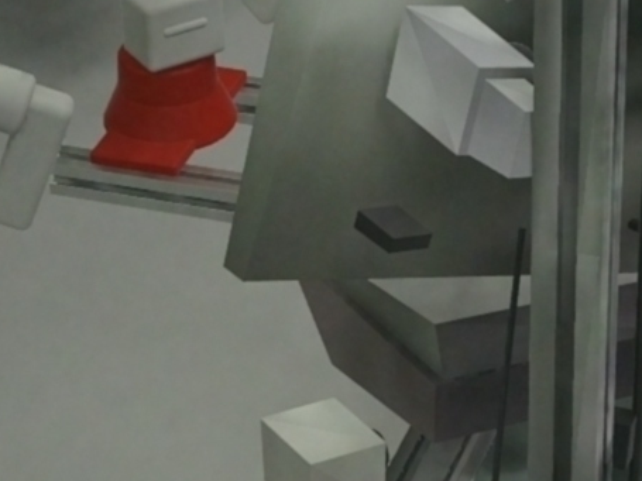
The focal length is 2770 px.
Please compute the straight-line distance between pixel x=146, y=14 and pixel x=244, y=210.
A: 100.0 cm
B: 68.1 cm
A
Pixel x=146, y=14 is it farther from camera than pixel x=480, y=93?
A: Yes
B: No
A
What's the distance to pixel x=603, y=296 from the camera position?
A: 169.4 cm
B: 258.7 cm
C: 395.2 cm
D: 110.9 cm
D
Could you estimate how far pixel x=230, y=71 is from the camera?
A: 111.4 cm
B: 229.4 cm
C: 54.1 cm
B
